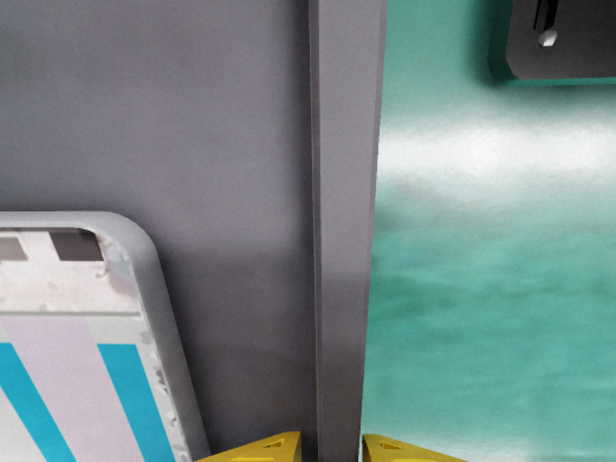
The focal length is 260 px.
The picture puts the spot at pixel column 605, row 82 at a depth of 3.2 inches.
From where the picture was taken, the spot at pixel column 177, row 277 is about 2.5 inches away.
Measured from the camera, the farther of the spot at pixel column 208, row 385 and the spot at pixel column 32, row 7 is the spot at pixel column 208, row 385.
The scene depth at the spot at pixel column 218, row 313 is 2.6 inches.
